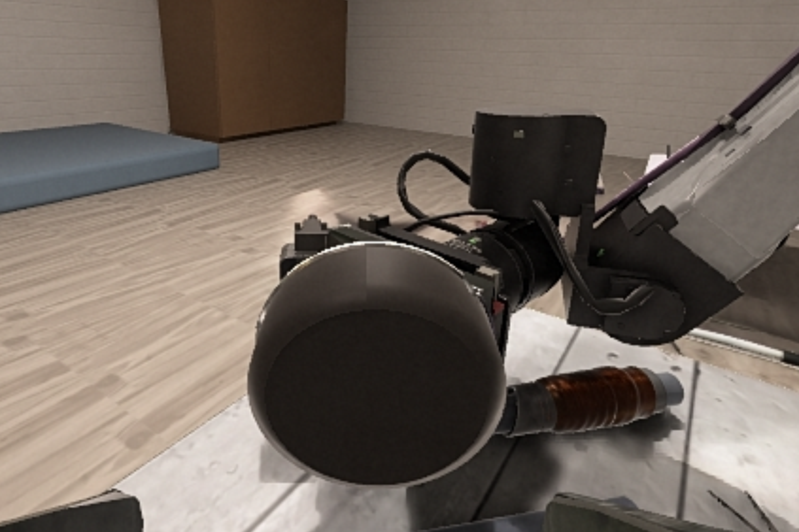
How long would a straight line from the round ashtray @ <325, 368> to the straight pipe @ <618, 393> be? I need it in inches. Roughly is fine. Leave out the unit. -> 11
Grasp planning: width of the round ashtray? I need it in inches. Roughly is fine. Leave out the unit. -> 3
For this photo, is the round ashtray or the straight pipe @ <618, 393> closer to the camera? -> round ashtray
